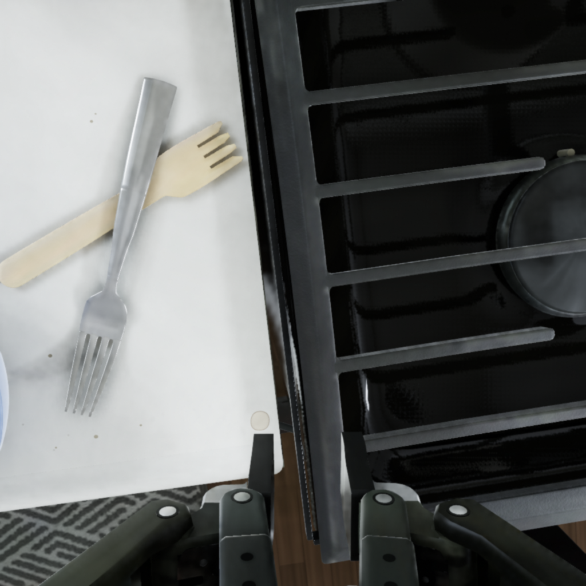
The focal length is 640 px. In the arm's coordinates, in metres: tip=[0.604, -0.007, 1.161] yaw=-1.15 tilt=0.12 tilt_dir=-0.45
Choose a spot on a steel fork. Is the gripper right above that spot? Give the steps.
Steel fork: pixel (157, 102)
Where the gripper would land: (245, 239)
Gap right in the picture ≈ -0.066 m
Gap up in the picture ≈ 0.141 m
Picture right, in the arm's axes = (cos(yaw), sin(yaw)) = (cos(-1.15), sin(-1.15)) = (0.408, -0.913)
Picture up, in the arm's axes = (-sin(yaw), cos(yaw)) = (0.913, 0.408)
Move = gap right * picture right + gap up * picture up = -0.066 * (0.408, -0.913) + 0.141 * (0.913, 0.408) = (0.102, 0.118) m
Goal = tip + move = (0.604, -0.007) + (0.102, 0.118) = (0.706, 0.111) m
Distance to move = sqrt(0.102^2 + 0.118^2) = 0.156 m
Lined up (within 0.02 m)? 0.156 >= 0.02, so no
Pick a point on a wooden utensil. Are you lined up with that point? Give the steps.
Wooden utensil: pixel (189, 176)
Where the gripper would land: (245, 239)
Gap right in the picture ≈ -0.049 m
Gap up in the picture ≈ 0.100 m
Picture right, in the arm's axes = (cos(yaw), sin(yaw)) = (cos(-1.15), sin(-1.15)) = (0.408, -0.913)
Picture up, in the arm's axes = (-sin(yaw), cos(yaw)) = (0.913, 0.408)
Move = gap right * picture right + gap up * picture up = -0.049 * (0.408, -0.913) + 0.100 * (0.913, 0.408) = (0.071, 0.086) m
Goal = tip + move = (0.604, -0.007) + (0.071, 0.086) = (0.675, 0.079) m
Distance to move = sqrt(0.071^2 + 0.086^2) = 0.112 m
Lined up (within 0.02 m)? 0.112 >= 0.02, so no
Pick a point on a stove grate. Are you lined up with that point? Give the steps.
Stove grate: pixel (270, 20)
Where the gripper would land: (245, 239)
Gap right in the picture ≈ -0.002 m
Gap up in the picture ≈ 0.182 m
Picture right, in the arm's axes = (cos(yaw), sin(yaw)) = (cos(-1.15), sin(-1.15)) = (0.408, -0.913)
Picture up, in the arm's axes = (-sin(yaw), cos(yaw)) = (0.913, 0.408)
Move = gap right * picture right + gap up * picture up = -0.002 * (0.408, -0.913) + 0.182 * (0.913, 0.408) = (0.165, 0.076) m
Goal = tip + move = (0.604, -0.007) + (0.165, 0.076) = (0.769, 0.069) m
Distance to move = sqrt(0.165^2 + 0.076^2) = 0.182 m
Lined up (within 0.02 m)? 0.182 >= 0.02, so no
